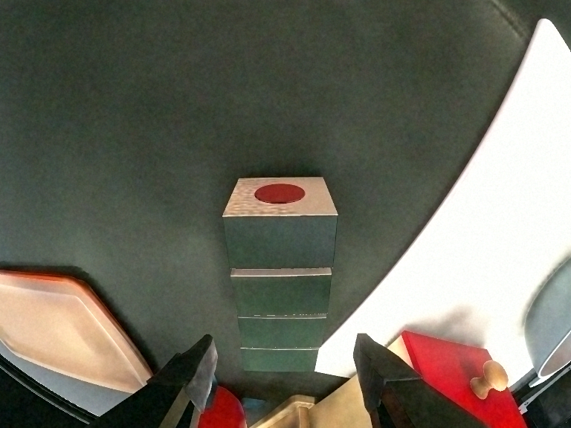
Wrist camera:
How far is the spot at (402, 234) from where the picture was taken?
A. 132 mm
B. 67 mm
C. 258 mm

A.

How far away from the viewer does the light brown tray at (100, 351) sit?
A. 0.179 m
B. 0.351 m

A.

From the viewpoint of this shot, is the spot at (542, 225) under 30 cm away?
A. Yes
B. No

A.

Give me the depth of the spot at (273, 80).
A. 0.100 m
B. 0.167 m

A.

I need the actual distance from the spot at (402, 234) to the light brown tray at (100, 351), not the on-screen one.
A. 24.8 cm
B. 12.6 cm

A.

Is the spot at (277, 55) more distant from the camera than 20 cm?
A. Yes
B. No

B.

